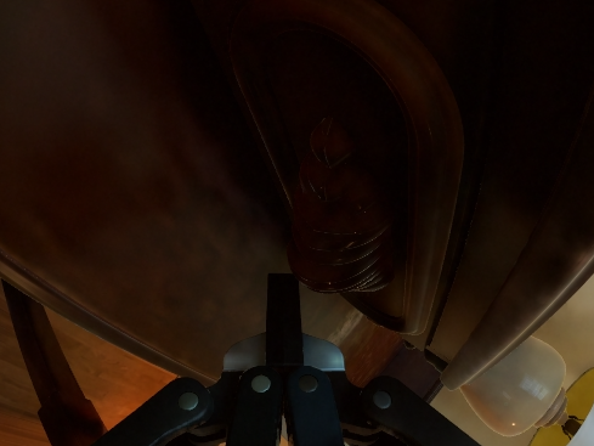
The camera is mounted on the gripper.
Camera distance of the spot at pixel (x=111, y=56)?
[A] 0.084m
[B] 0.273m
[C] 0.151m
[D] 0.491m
A
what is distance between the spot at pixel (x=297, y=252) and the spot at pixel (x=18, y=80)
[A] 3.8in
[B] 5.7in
A
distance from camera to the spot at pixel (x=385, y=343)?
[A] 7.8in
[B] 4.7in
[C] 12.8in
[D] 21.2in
D
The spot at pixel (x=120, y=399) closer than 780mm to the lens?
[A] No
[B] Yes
A
